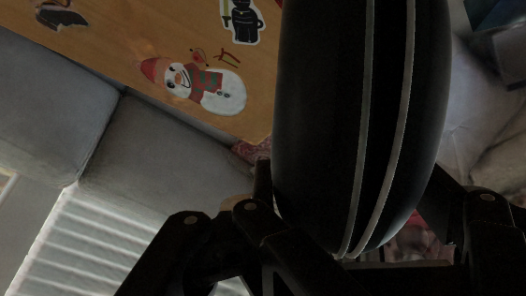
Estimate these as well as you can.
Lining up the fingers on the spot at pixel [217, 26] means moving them 8.5 cm left and 5.1 cm up.
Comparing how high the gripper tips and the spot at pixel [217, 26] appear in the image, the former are lower.
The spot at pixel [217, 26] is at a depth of 39.8 cm.
